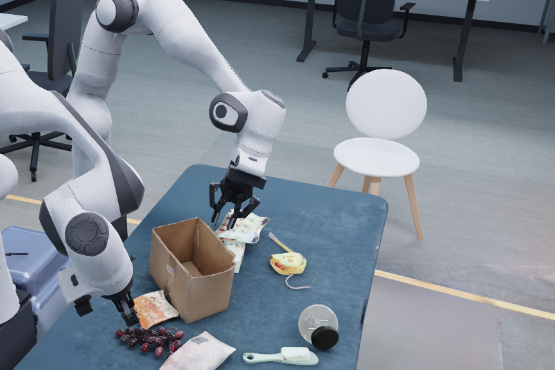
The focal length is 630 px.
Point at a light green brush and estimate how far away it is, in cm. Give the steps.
Location: (310, 357)
Endpoints: (242, 354), (317, 356)
Size in pixels = √((317 - 242)² + (356 - 354)²) = 75 px
Actual size ≈ 17.1 cm
Distance = focal length · actual size / size in pixels = 630 · 17.1 / 75 = 143.6 cm
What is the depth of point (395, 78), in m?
3.078
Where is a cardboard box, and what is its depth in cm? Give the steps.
Location: (191, 242)
Endpoints: (163, 225), (225, 309)
Size in pixels = √((225 - 163)² + (309 - 225)²) = 104 px
Actual size ≈ 27.5 cm
Distance = focal length · actual size / size in pixels = 630 · 27.5 / 104 = 166.6 cm
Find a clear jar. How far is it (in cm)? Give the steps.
Location: (320, 317)
Endpoints: (299, 330), (334, 312)
Size in pixels = √((334 - 299)² + (330 - 312)²) = 39 px
Actual size ≈ 9.2 cm
Distance = focal length · actual size / size in pixels = 630 · 9.2 / 39 = 148.6 cm
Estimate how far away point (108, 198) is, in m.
1.056
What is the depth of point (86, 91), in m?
1.783
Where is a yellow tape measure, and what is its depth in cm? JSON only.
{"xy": [293, 266], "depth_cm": 170.6}
